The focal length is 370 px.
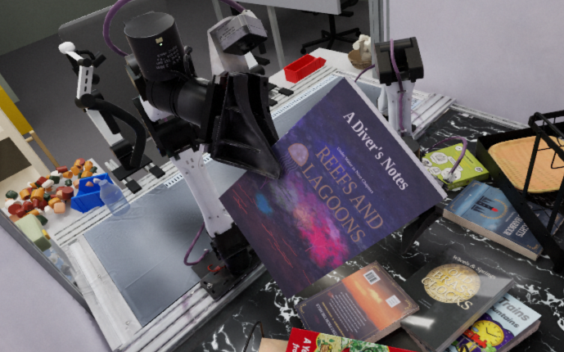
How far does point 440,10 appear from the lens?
115.7cm

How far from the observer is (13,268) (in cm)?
63.5

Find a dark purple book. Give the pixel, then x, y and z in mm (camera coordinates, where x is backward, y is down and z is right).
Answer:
(331, 189), at (-396, 14, 53)

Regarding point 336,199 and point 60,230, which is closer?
point 336,199

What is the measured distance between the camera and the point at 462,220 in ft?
2.90

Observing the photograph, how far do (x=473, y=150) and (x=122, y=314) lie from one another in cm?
103.2

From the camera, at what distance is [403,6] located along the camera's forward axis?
124.5 cm

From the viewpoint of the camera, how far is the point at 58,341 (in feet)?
1.93

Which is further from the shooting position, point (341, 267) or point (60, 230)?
point (60, 230)

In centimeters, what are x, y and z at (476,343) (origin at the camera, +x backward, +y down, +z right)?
(-66.0, 29.4, 34.2)

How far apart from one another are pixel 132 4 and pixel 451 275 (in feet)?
5.00

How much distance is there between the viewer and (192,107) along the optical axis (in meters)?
0.44

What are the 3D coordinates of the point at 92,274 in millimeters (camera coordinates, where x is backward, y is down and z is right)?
(-1021, 267, -514)

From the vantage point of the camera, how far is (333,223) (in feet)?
1.32

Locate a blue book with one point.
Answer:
(502, 219)

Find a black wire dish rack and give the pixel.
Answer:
(529, 215)

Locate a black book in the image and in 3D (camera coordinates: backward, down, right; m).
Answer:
(448, 299), at (-0.721, 0.236, 0.319)

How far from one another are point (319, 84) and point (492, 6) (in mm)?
676

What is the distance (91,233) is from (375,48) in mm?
950

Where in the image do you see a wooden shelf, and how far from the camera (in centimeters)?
(272, 349), 58.9 centimeters

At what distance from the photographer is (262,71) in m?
1.54

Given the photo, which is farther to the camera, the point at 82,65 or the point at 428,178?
the point at 82,65
